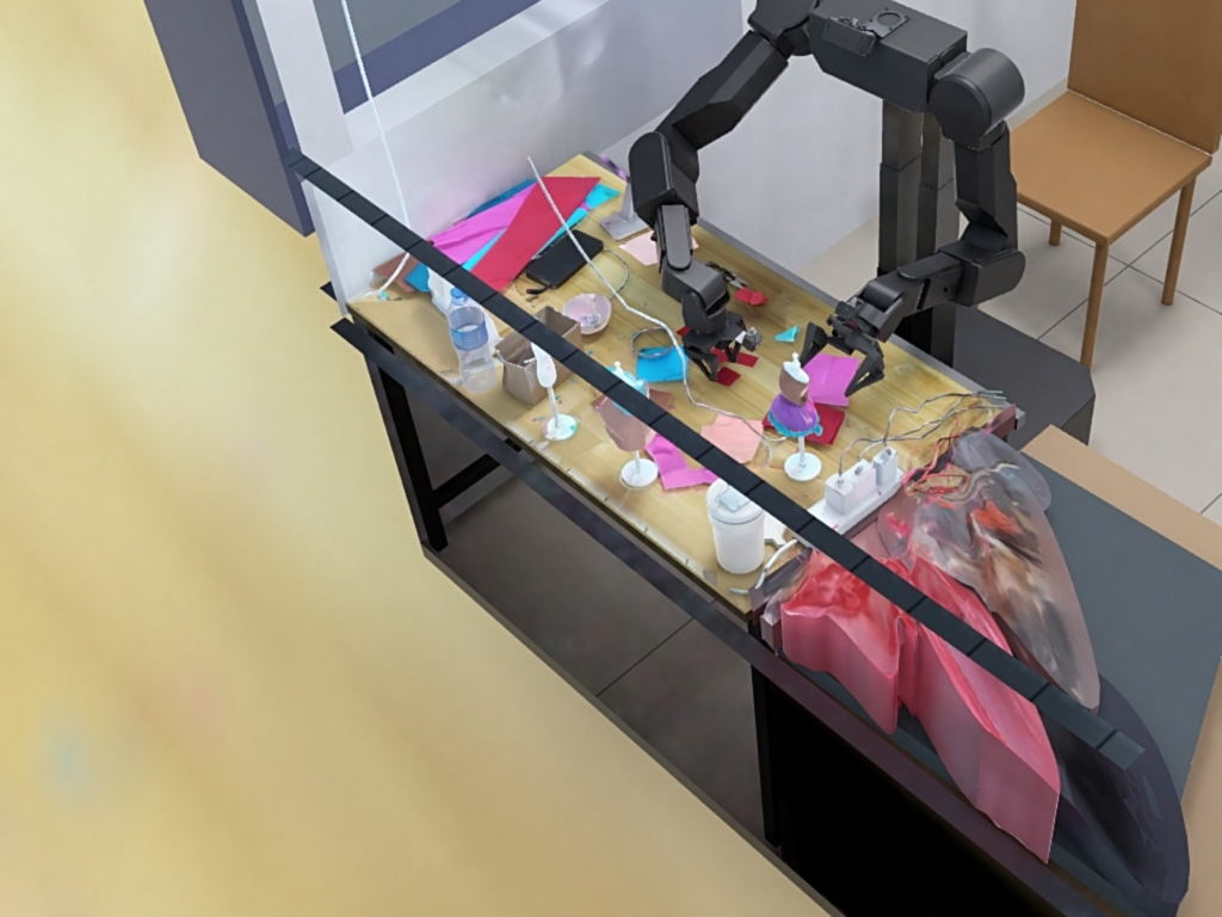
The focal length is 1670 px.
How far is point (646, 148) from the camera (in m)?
3.015
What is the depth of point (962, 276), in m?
2.949
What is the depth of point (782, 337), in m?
3.074
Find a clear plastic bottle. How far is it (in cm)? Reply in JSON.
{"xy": [480, 376], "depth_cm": 302.5}
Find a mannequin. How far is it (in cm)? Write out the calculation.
Position in the image: (798, 466)
Endpoints: (772, 424), (817, 413)
Span in the image = sqrt((817 - 772)**2 + (424 - 413)**2) = 46 px
Real span ~ 7.8 cm
Distance from the camera = focal length * real span / span in the image = 1670 * 7.8 / 46 = 283.2 cm
